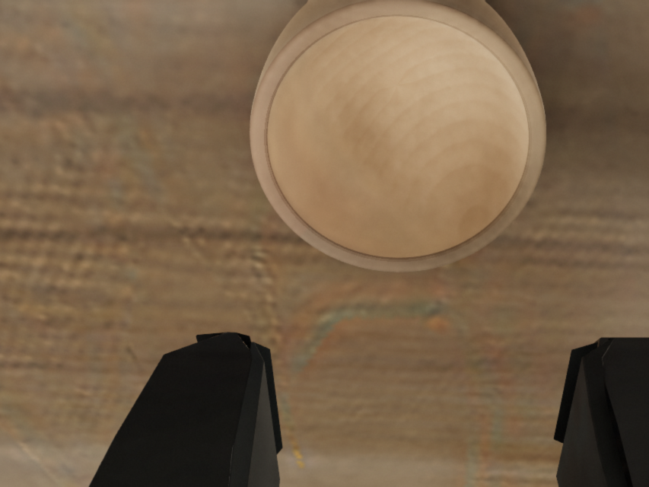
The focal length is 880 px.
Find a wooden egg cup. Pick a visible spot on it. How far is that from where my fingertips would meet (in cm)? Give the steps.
Where the fingertips would meet: at (419, 394), depth ≈ 11.0 cm
Wooden egg cup: at (390, 126), depth ≈ 17.1 cm
Ahead = object depth - fingertip depth = 17.1 - 11.0 = 6.1 cm
Right of the fingertips ≈ -0.3 cm
Down from the fingertips ≈ -4.1 cm
Straight-line distance = √(ahead² + right² + down²) = √(6.1² + (-0.3)² + (-4.1)²) = 7.4 cm
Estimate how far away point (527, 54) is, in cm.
19.3
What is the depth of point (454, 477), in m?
0.251
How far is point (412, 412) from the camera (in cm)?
24.0
